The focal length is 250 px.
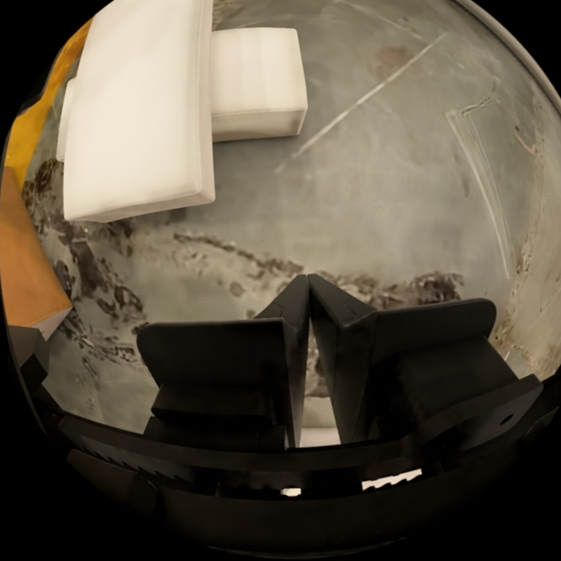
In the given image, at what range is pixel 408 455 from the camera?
26mm

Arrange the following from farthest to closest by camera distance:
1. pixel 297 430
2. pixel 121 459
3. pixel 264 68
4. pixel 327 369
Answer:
pixel 264 68 → pixel 327 369 → pixel 297 430 → pixel 121 459

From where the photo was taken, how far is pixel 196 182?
0.352ft

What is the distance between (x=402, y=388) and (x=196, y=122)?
0.13m

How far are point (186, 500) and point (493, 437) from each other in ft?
0.16

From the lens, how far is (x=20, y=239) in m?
0.16

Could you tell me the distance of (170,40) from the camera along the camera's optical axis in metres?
0.09

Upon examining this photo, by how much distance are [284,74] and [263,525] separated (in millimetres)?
213

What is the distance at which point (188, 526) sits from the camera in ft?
0.04

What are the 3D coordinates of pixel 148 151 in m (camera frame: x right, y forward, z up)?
(-0.066, 0.102, 0.064)

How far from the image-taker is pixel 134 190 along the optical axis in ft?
0.34

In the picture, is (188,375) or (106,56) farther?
(106,56)

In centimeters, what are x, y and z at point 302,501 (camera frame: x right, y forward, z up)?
(0.2, 1.5, -1.9)

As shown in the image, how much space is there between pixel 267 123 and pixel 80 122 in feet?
0.44

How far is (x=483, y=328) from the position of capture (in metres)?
0.04

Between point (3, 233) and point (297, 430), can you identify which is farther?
point (3, 233)

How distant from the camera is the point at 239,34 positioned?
128mm
